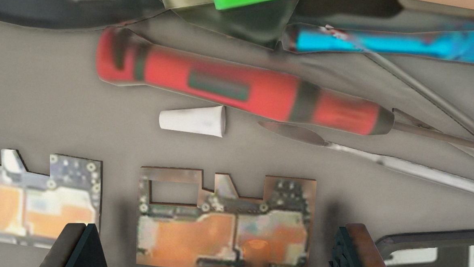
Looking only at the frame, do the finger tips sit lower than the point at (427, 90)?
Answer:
Yep.
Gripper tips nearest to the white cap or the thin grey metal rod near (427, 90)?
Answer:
The closer one is the white cap.
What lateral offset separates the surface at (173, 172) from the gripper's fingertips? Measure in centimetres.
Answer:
Looks like 1.7 centimetres left.
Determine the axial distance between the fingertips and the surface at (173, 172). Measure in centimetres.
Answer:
Still 2.8 centimetres.
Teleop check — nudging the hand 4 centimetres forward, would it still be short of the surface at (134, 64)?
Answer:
nope
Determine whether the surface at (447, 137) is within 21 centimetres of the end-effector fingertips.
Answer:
yep
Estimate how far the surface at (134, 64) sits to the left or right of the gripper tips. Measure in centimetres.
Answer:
Just about 2.5 centimetres left.
